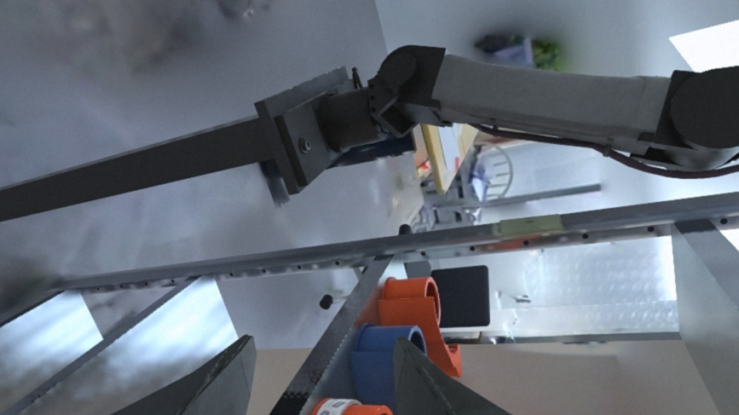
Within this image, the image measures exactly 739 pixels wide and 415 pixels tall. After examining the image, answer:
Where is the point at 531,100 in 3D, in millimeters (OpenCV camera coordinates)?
(148, -98, 410)

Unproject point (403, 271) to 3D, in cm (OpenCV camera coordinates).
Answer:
(5.4, 10.1, 70.5)

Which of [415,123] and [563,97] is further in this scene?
[415,123]

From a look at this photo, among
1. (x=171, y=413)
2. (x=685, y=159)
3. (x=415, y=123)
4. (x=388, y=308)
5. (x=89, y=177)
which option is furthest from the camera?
(x=89, y=177)

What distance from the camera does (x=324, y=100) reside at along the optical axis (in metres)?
0.496

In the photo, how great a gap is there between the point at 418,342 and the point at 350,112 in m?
0.286

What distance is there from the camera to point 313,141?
0.469 m

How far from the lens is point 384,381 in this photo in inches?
18.87

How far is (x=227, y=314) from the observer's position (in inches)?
34.40

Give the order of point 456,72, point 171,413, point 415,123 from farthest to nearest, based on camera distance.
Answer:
1. point 415,123
2. point 456,72
3. point 171,413

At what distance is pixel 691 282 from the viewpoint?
512 mm

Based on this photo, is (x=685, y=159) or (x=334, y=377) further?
(x=334, y=377)

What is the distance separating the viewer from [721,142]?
0.331 meters

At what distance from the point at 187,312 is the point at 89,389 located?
198 millimetres

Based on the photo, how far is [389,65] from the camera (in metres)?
0.451

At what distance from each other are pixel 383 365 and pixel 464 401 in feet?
1.341

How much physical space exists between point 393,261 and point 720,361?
391 mm

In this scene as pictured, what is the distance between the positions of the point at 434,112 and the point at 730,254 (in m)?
0.334

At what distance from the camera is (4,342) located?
859 millimetres

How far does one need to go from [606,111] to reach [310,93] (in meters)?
0.299

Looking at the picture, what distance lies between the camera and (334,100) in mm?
494

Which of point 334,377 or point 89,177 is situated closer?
point 334,377

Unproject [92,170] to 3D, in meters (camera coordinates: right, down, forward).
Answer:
(-0.408, -0.054, 0.642)
